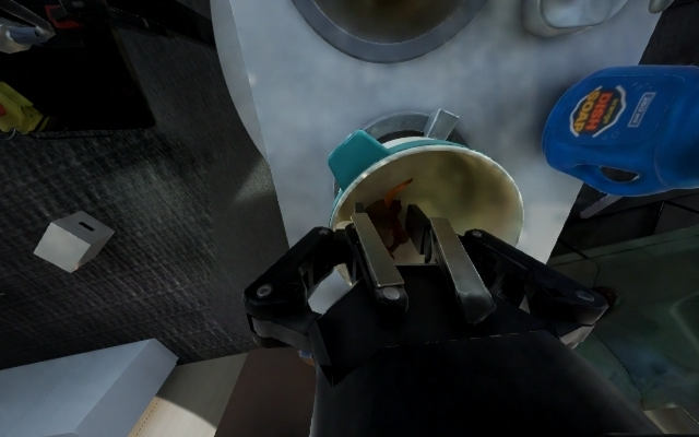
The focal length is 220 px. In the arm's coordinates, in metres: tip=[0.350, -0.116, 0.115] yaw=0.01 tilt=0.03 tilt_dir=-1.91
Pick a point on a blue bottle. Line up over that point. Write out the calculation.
Blue bottle: at (585, 127)
Going straight down, the gripper lands at: (381, 204)
Gap right in the image ≈ 0.134 m
Gap up in the image ≈ 0.067 m
Image right, in the arm's axes = (cos(yaw), sin(yaw)) = (cos(0.01), sin(0.01)) = (1.000, 0.010)
Image up, in the arm's axes = (-sin(yaw), cos(yaw)) = (-0.010, 1.000)
Move = gap right × image right + gap up × image up = 0.134 × (1.000, 0.010) + 0.067 × (-0.010, 1.000) = (0.133, 0.068) m
Target = tip + move = (0.350, -0.116) + (0.133, 0.068) = (0.483, -0.048) m
Distance to move = √(0.133² + 0.068²) = 0.149 m
Lined up before the move (within 0.02 m)? 0.149 ≥ 0.02, so no
